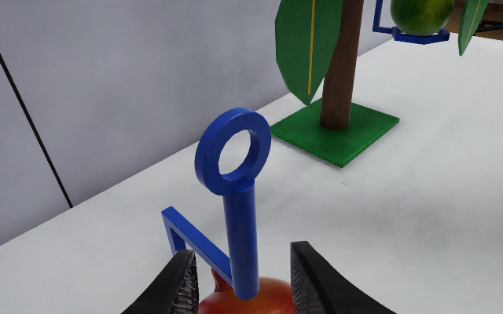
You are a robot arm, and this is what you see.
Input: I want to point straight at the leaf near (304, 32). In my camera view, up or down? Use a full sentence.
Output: To point right at the leaf near (304, 32), the image-frame shift for the gripper is up.
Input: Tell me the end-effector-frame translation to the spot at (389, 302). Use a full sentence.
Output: Along the gripper's own axes, the spot at (389, 302) is offset from the fingertips by 4.0 in to the right, 3.6 in down and 3.3 in forward.
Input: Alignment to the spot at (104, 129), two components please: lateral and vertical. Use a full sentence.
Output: You point straight at the spot at (104, 129) after moving 5.1 in to the left and 0.1 in up.
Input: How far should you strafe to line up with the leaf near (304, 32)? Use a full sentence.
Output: Compared with the fingertips, the leaf near (304, 32) sits off to the side by 2.0 in to the right.
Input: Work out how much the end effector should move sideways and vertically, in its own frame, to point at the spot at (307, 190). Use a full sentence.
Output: Aligning the claw with the spot at (307, 190) in the tool frame takes 2.6 in to the right and 2.2 in down.
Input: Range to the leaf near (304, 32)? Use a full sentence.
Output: The range from the camera to the leaf near (304, 32) is 9.9 in.
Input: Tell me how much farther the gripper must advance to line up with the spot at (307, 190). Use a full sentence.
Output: To be level with the spot at (307, 190), the gripper must still advance 7.9 in.
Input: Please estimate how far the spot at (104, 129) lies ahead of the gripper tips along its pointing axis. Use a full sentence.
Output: Along the gripper's pointing direction, the spot at (104, 129) lies ahead of the fingertips by 8.7 in.
